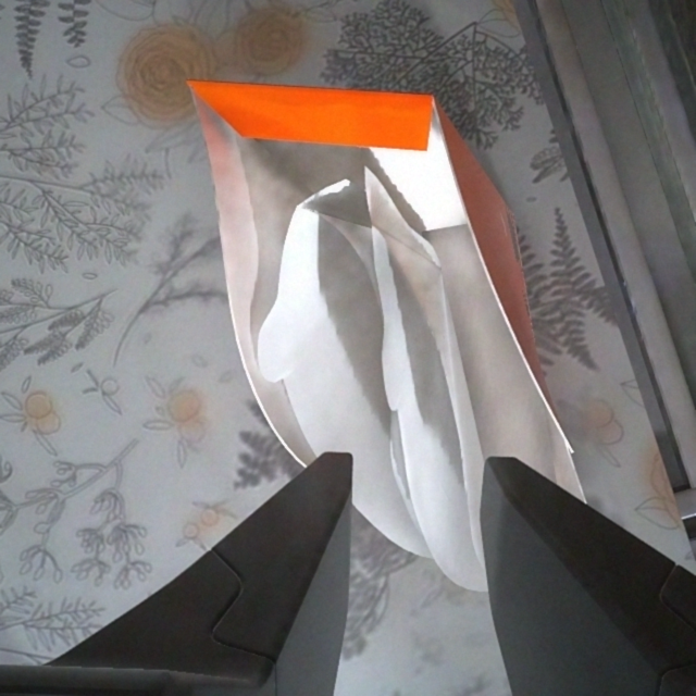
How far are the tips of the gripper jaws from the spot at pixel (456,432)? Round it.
approx. 0.15 meters
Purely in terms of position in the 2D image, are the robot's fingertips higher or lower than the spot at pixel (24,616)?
higher
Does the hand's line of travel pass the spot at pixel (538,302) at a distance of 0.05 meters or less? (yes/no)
no
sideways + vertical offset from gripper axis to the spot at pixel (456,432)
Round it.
right 0.02 meters, then down 0.06 meters
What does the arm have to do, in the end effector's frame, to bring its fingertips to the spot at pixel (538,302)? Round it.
right 0.06 meters, then down 0.03 meters, then forward 0.18 meters
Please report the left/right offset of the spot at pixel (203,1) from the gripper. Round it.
left 0.07 meters
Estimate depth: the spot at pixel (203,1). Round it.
approx. 0.30 meters
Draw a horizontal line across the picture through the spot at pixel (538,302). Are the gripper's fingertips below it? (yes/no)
yes
